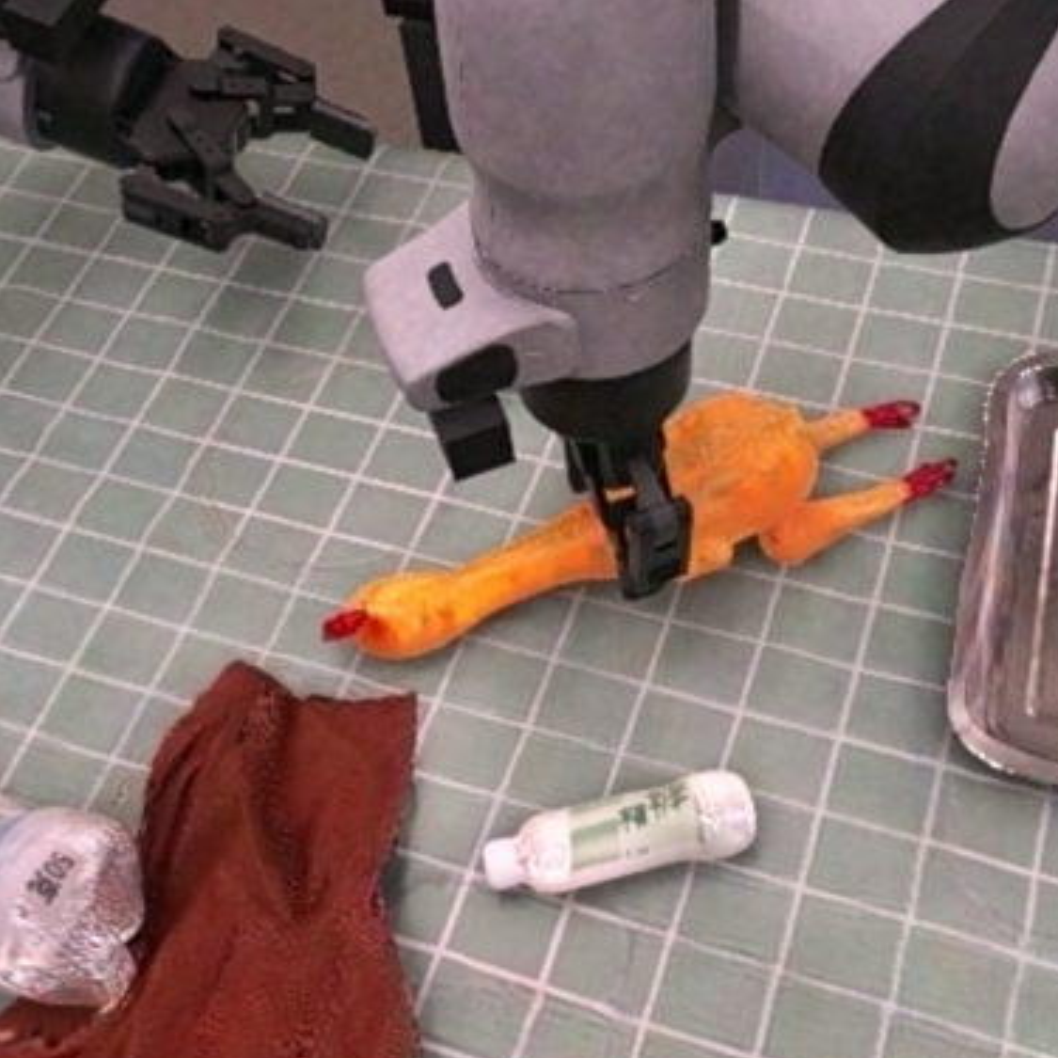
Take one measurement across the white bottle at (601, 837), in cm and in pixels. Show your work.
Real size ≈ 10.5 cm
Edges: (516, 856), (753, 806)
Size in pixels = √((753 − 516)² + (856 − 806)²) = 242 px
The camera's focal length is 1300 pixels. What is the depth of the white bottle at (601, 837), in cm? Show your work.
Distance = focal length × real size ÷ size in pixels = 1300 × 10.5 ÷ 242 = 56.4 cm
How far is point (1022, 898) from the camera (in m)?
0.560
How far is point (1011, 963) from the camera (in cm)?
54.5
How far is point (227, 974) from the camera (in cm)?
55.8
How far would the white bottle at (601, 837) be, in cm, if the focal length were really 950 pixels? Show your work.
Distance = focal length × real size ÷ size in pixels = 950 × 10.5 ÷ 242 = 41.2 cm
